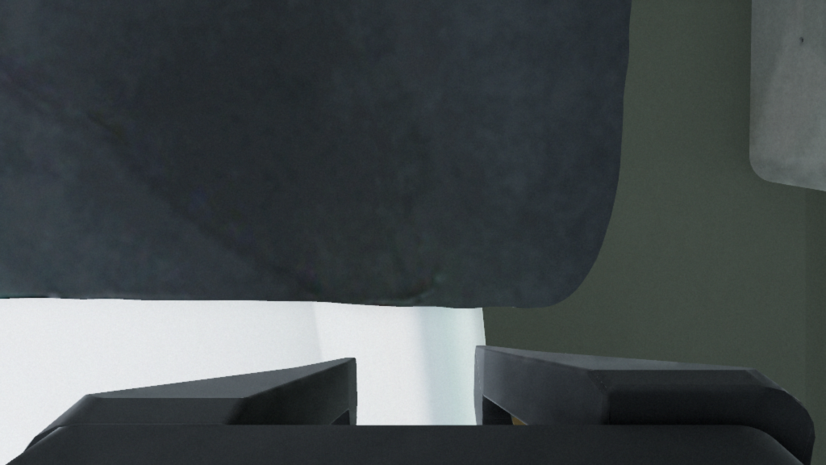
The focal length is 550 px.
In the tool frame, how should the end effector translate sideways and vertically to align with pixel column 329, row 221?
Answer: Move 0.031 m left and 0.023 m up.
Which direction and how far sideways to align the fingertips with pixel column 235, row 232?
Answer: 0.067 m left, more or less.
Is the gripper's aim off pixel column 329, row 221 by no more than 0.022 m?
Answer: No.
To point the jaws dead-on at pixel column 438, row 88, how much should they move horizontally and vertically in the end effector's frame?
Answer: Adjust 0.008 m right and 0.070 m up.
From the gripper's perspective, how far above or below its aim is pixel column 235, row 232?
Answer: Moving 0.019 m up aligns it.
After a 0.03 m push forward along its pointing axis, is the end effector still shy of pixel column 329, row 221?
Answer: Yes.
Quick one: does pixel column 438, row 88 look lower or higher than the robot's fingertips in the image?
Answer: In the image, pixel column 438, row 88 appears higher than the robot's fingertips.
